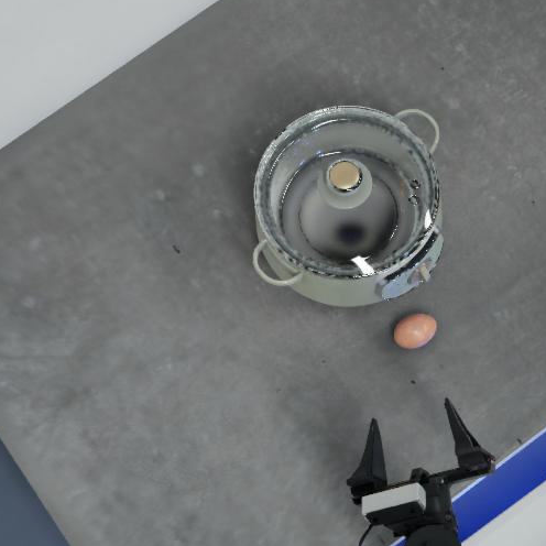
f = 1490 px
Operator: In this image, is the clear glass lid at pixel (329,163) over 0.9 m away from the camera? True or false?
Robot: true
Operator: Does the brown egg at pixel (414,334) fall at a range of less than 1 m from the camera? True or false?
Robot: false
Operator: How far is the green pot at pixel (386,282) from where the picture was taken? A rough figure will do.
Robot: Roughly 1.9 m.
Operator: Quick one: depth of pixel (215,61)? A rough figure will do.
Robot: It's about 2.1 m away.
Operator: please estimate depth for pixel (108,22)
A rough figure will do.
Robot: About 2.0 m from the camera.
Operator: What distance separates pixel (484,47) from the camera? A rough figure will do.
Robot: About 2.1 m from the camera.
